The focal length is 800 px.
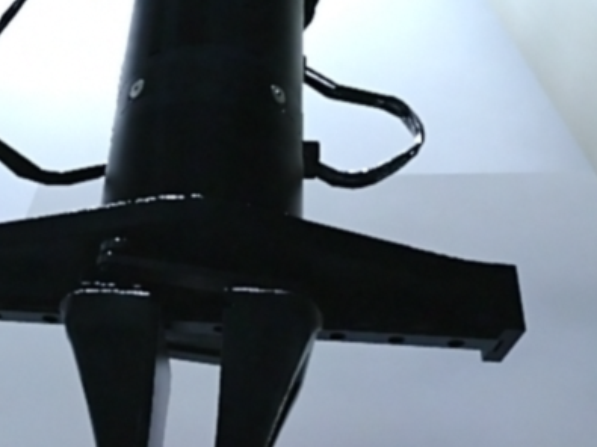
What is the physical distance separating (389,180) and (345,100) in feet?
3.518

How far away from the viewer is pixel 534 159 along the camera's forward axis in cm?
139.3

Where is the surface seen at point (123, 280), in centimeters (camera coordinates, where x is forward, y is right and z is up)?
(21.3, -4.8, -1.5)

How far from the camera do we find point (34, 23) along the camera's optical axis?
190.2 centimetres

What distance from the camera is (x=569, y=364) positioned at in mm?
999

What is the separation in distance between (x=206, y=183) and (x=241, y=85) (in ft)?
0.115

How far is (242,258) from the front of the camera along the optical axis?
19.8 cm

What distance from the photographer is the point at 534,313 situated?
1.073 metres

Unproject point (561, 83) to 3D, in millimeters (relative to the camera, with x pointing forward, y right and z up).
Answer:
(1511, 453, 243)

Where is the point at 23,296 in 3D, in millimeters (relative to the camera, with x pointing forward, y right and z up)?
(202, -72, -19)

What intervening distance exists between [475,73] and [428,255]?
4.977 ft

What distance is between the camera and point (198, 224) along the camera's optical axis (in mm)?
186

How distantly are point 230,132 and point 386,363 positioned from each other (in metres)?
0.811

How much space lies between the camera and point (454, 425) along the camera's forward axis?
2.989 feet

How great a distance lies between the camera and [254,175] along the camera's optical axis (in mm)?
204

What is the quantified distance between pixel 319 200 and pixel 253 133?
42.17 inches

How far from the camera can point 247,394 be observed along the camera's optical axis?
17.8 centimetres
